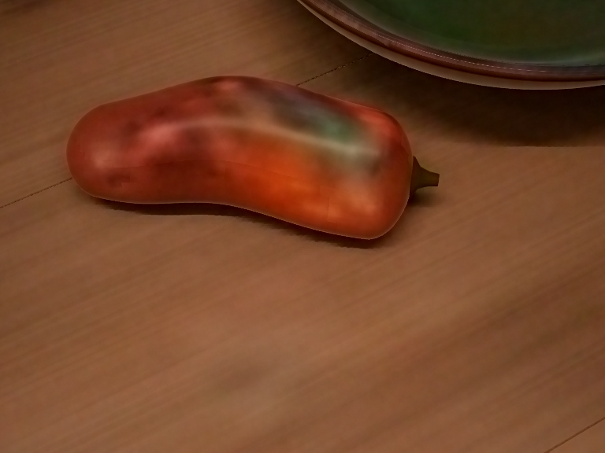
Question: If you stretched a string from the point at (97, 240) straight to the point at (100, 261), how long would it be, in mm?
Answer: The point at (97, 240) and the point at (100, 261) sit about 8 mm from each other.

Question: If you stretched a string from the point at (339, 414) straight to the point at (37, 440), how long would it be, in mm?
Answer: The point at (339, 414) and the point at (37, 440) sit about 86 mm from each other.

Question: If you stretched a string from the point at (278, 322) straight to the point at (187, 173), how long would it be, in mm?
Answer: The point at (278, 322) and the point at (187, 173) sit about 53 mm from each other.

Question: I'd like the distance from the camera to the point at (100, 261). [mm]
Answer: From the lens, the point at (100, 261) is about 262 mm away.

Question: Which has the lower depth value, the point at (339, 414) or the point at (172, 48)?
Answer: In the depth comparison of the point at (339, 414) and the point at (172, 48), the closer one is the point at (339, 414).

